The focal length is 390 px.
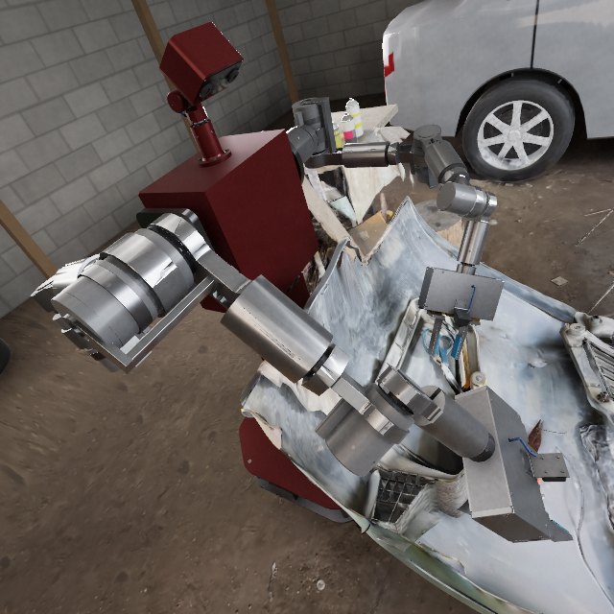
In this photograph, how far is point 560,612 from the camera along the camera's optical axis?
21.73 inches

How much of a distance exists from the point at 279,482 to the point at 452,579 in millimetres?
664

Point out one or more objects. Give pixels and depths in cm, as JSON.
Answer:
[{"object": "blue handled scissors", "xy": [439, 356], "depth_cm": 83.4}]

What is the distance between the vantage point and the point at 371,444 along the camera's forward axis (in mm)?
352

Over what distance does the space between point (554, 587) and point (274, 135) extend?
0.889m

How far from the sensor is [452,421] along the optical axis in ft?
1.231

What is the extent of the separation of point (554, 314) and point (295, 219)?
2.137ft

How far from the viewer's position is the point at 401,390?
349 mm

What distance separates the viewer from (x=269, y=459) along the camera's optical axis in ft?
3.923

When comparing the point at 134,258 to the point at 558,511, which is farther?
the point at 558,511

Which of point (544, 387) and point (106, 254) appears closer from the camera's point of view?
point (106, 254)

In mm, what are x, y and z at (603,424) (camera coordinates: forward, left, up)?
(756, -577, -229)

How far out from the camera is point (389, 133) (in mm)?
2121

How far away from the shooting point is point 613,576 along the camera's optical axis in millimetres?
598

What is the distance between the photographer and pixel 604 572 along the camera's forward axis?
0.603m

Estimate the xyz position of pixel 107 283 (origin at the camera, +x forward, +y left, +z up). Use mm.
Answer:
(296, 152, 18)

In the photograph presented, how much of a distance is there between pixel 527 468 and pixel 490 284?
41.6 centimetres
